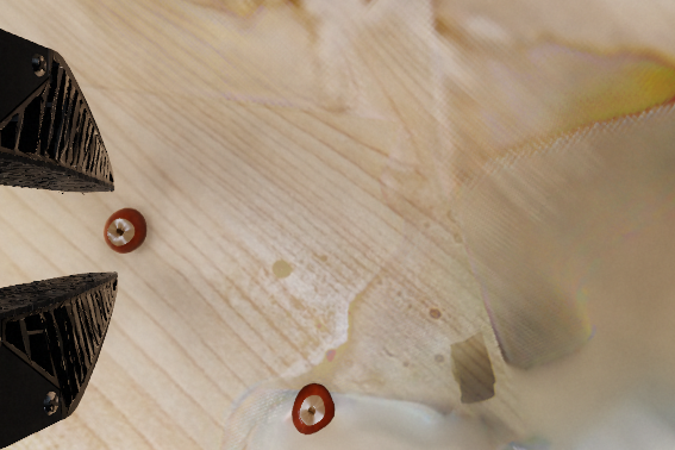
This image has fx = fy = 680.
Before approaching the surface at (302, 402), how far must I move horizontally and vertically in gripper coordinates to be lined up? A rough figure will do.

right 0.06 metres, down 0.05 metres

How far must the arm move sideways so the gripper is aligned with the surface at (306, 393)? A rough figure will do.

right 0.06 metres

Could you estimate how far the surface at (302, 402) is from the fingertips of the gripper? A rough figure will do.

0.08 metres

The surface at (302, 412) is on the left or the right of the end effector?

right

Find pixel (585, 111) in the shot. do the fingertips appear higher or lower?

lower

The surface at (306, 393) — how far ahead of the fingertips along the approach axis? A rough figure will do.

0.02 metres

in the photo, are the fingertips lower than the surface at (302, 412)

no

